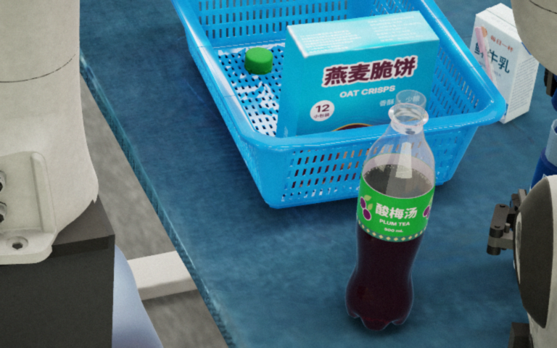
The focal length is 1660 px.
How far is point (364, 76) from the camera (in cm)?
155.5
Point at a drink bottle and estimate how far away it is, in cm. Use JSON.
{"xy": [405, 206], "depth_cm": 137.9}
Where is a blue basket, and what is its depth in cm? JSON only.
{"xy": [262, 164], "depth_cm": 155.1}
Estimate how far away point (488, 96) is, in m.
1.60
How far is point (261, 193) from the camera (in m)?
1.60
